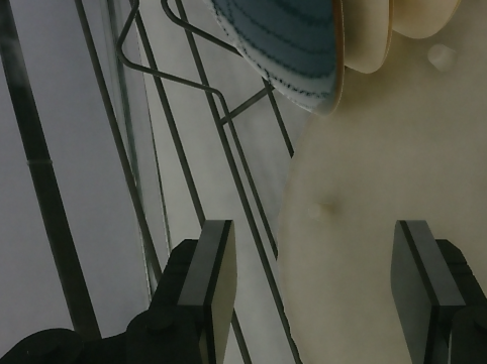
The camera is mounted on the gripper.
What's the planar correction from the current tool axis to point [393, 353]? Give it in inches. Leave out the unit. Count left and up as positive. (-1.1, -1.9)
In which direction and by how much should the end effector translate sideways to align with point [262, 314]? Give it in inches. Leave out the unit. Positive means left. 1.0
Which direction along each gripper axis, and how far, to get the fingertips on point [32, 309]? Give it in inches. Leave out the unit. Positive means left and up and forward. (7.8, -6.9, 8.0)
Up-down offset from the TCP line to point [262, 314], per the wrist camera? Give it in inches. Leave out the unit. Count up as positive. -5.0
How much approach distance remains between the fingertips and the dark wire dish rack located at [62, 228]? Give it in inches. Leave out the unit. 3.3
